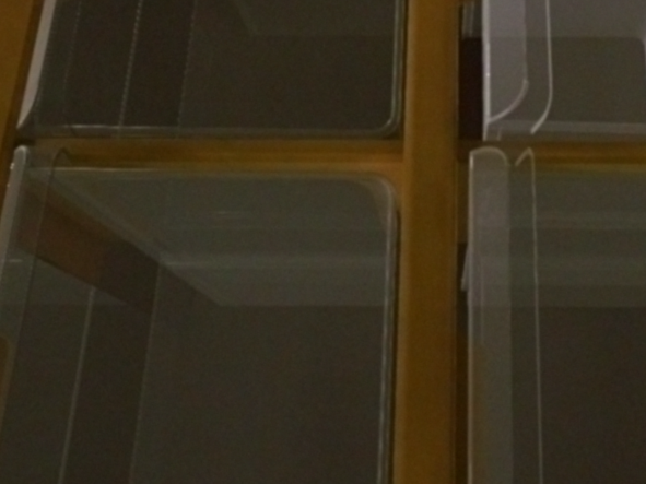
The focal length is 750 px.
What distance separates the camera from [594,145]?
0.151 m

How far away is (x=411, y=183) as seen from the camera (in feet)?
0.502

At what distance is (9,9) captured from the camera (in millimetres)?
183

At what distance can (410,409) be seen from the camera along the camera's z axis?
0.458 feet

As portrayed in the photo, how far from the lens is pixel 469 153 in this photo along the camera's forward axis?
0.155 meters

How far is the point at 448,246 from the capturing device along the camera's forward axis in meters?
0.148

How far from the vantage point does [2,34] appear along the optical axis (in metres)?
0.181

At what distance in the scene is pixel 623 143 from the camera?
0.150m
